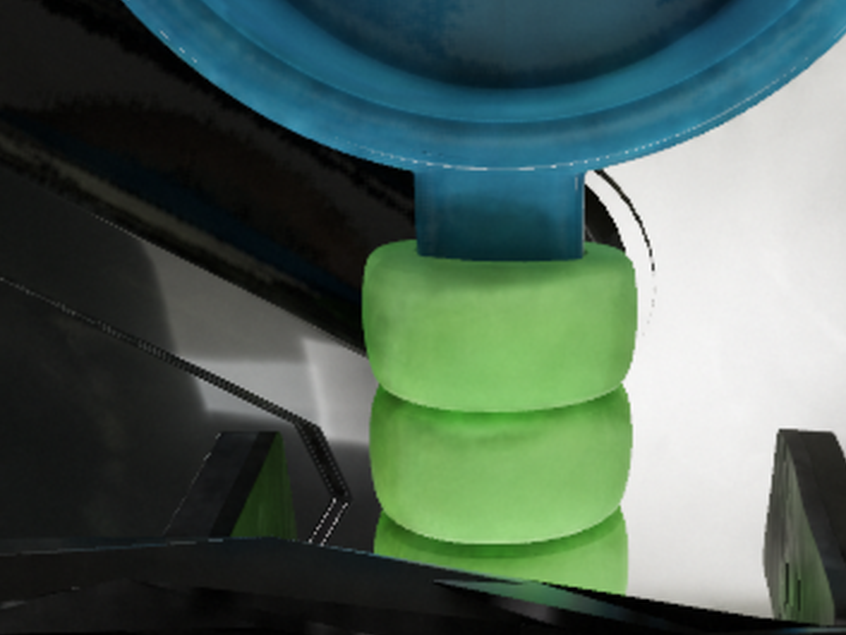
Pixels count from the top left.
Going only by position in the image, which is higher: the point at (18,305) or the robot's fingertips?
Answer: The point at (18,305).
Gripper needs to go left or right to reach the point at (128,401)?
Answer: Left.
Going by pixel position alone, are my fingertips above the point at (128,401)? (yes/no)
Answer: No.
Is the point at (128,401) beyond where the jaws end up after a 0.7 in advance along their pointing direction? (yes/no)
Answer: Yes.
